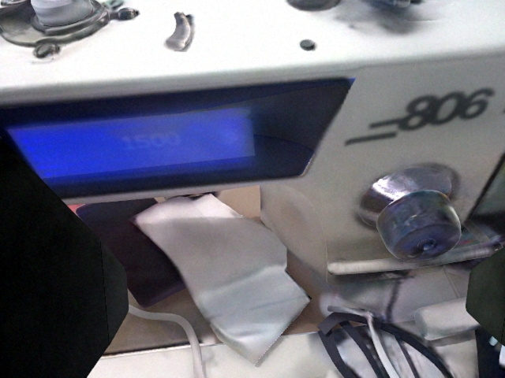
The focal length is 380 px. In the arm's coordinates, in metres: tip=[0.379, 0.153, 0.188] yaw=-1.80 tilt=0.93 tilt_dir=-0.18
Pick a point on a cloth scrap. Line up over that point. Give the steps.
Cloth scrap: pixel (219, 279)
Where the gripper would land: below the image
Error right in the image ≈ -0.053 m
Error up in the image ≈ 0.108 m
Image right, in the arm's axes = (cos(yaw), sin(yaw)) = (cos(-1.80), sin(-1.80)) = (-0.227, -0.974)
Image up, in the arm's axes = (-sin(yaw), cos(yaw)) = (0.974, -0.227)
Move = error right × image right + error up × image up = -0.053 × (-0.227, -0.974) + 0.108 × (0.974, -0.227) = (0.117, 0.027) m
New position = tip + move = (0.379, 0.153) + (0.117, 0.027) = (0.496, 0.180) m
Distance to move = √(0.117² + 0.027²) = 0.120 m
Lined up before the move (within 0.02 m)? 0.120 ≥ 0.02, so no
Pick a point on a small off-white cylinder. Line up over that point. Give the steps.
Small off-white cylinder: pixel (447, 324)
Where the gripper would land: below the image
Error right in the image ≈ 0.116 m
Error up in the image ≈ 0.062 m
Image right, in the arm's axes = (cos(yaw), sin(yaw)) = (cos(-1.80), sin(-1.80)) = (-0.227, -0.974)
Image up, in the arm's axes = (-sin(yaw), cos(yaw)) = (0.974, -0.227)
Move = error right × image right + error up × image up = 0.116 × (-0.227, -0.974) + 0.062 × (0.974, -0.227) = (0.034, -0.127) m
New position = tip + move = (0.379, 0.153) + (0.034, -0.127) = (0.413, 0.026) m
Distance to move = √(0.034² + (-0.127)²) = 0.131 m
Lined up before the move (within 0.02 m)? 0.131 ≥ 0.02, so no
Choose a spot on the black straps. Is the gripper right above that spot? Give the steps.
Black straps: pixel (334, 357)
Where the gripper would land: below the image
Error right in the image ≈ 0.035 m
Error up in the image ≈ 0.046 m
Image right, in the arm's axes = (cos(yaw), sin(yaw)) = (cos(-1.80), sin(-1.80)) = (-0.227, -0.974)
Image up, in the arm's axes = (-sin(yaw), cos(yaw)) = (0.974, -0.227)
Move = error right × image right + error up × image up = 0.035 × (-0.227, -0.974) + 0.046 × (0.974, -0.227) = (0.037, -0.045) m
New position = tip + move = (0.379, 0.153) + (0.037, -0.045) = (0.416, 0.108) m
Distance to move = √(0.037² + (-0.045)²) = 0.058 m
Lined up (within 0.02 m)? 0.058 ≥ 0.02, so no
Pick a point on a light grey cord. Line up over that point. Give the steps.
Light grey cord: pixel (198, 355)
Where the gripper would land: below the image
Error right in the image ≈ -0.067 m
Error up in the image ≈ 0.049 m
Image right, in the arm's axes = (cos(yaw), sin(yaw)) = (cos(-1.80), sin(-1.80)) = (-0.227, -0.974)
Image up, in the arm's axes = (-sin(yaw), cos(yaw)) = (0.974, -0.227)
Move = error right × image right + error up × image up = -0.067 × (-0.227, -0.974) + 0.049 × (0.974, -0.227) = (0.063, 0.054) m
New position = tip + move = (0.379, 0.153) + (0.063, 0.054) = (0.442, 0.207) m
Distance to move = √(0.063² + 0.054²) = 0.083 m
Lined up before the move (within 0.02 m)? 0.083 ≥ 0.02, so no
